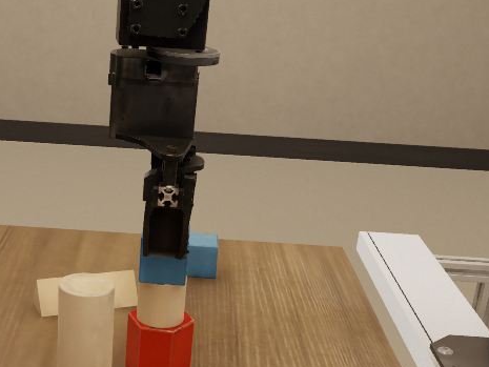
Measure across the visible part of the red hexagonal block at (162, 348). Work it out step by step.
Actual size: about 4.2 cm
Edges: (126, 346), (192, 350)
Apparent size = sqrt((192 - 126)^2 + (350 - 346)^2) = 66 px
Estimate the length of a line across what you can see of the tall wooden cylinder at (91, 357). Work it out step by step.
Actual size: about 2.9 cm
Edges: (58, 357), (112, 358)
Apparent size = sqrt((112 - 58)^2 + (358 - 357)^2) = 54 px
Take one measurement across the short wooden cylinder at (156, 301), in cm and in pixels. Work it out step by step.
Actual size: about 2.8 cm
Edges: (138, 301), (184, 301)
Apparent size = 184 - 138 = 46 px
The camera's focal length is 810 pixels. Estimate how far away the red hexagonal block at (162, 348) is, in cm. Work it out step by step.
Distance = focal length * actual size / apparent size = 810 * 4.2 / 66 = 51.5 cm
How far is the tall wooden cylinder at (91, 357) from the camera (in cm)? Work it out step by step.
Distance = focal length * actual size / apparent size = 810 * 2.9 / 54 = 43.5 cm
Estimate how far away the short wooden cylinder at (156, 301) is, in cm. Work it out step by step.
Distance = focal length * actual size / apparent size = 810 * 2.8 / 46 = 49.3 cm
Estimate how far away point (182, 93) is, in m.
0.433
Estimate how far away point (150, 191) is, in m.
0.428
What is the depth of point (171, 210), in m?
0.439
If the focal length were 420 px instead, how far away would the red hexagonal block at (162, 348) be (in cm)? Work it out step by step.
Distance = focal length * actual size / apparent size = 420 * 4.2 / 66 = 26.7 cm
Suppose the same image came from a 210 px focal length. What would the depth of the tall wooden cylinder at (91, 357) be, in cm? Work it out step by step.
Distance = focal length * actual size / apparent size = 210 * 2.9 / 54 = 11.3 cm
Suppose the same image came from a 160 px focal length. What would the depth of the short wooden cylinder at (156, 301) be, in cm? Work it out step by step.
Distance = focal length * actual size / apparent size = 160 * 2.8 / 46 = 9.7 cm
